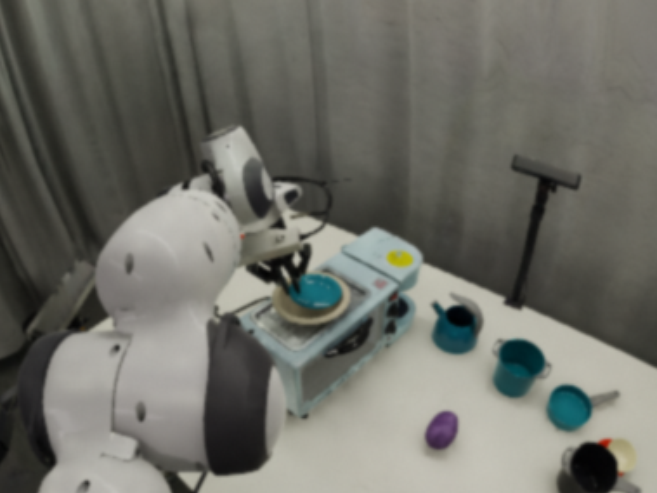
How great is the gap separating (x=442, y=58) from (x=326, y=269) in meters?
0.71

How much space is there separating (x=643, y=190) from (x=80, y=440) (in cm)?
124.5

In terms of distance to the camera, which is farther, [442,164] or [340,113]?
[340,113]

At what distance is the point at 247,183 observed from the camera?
1.965 feet

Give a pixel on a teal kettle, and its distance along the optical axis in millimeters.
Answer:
(456, 335), 1016 millimeters

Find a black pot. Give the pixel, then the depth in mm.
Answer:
(593, 467), 738 mm

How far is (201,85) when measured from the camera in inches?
74.75

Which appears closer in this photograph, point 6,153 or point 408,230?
point 408,230

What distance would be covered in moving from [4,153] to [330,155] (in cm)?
172.2

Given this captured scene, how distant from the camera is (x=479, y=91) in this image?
115.4cm

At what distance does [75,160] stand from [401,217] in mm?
1804

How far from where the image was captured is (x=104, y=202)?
2356mm

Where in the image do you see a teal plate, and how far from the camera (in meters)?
(312, 295), 0.872 meters

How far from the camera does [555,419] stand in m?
0.84

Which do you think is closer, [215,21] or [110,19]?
[215,21]

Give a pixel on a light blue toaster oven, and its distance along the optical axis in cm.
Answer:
[331, 351], 81.8 cm

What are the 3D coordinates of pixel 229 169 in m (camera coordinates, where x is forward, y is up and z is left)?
(0.612, 0.111, 0.140)

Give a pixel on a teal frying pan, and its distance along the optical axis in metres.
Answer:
(567,400), 0.897 metres

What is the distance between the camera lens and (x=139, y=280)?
0.29m

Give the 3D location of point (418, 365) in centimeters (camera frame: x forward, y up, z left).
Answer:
(101.7, -27.9, -22.2)

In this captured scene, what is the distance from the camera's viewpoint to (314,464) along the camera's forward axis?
2.670 feet

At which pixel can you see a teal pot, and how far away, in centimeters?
(510, 354), 98.8 centimeters

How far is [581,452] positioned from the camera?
73.8 cm
